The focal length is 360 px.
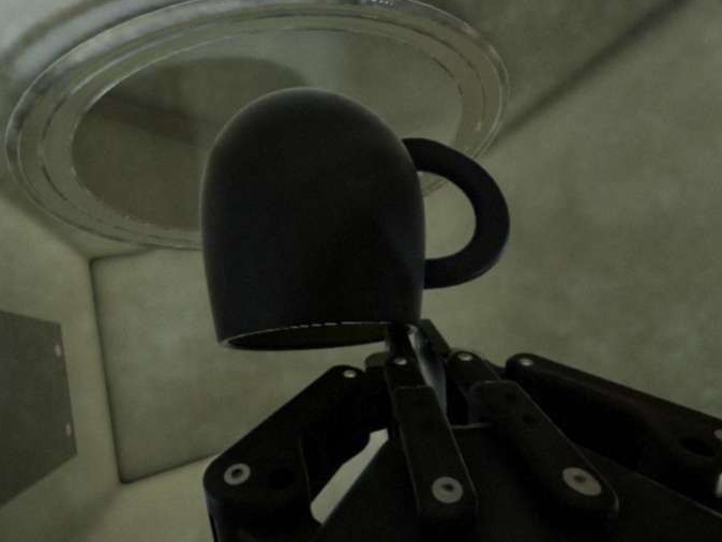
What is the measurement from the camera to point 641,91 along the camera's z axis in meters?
0.216

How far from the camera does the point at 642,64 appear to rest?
0.214m

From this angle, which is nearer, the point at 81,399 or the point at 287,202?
the point at 287,202

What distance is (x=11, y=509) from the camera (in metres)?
0.156

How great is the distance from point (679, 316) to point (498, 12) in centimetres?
19.2

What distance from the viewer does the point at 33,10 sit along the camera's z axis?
0.388 ft

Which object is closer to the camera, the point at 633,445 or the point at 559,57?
the point at 633,445

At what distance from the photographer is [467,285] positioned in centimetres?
36.4

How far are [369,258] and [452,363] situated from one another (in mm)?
46

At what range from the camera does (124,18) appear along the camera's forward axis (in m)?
0.130

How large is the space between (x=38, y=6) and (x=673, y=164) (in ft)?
0.961

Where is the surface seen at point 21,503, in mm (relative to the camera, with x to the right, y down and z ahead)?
(-167, 115, 164)

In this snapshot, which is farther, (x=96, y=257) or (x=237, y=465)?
(x=96, y=257)

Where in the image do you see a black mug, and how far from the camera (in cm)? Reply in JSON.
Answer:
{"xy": [280, 191], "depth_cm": 12.4}

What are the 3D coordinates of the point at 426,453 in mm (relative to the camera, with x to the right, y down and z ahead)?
(14, 39, 76)

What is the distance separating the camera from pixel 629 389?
0.342 ft

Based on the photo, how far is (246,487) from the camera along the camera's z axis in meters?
0.074

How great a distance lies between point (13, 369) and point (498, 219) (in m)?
0.258
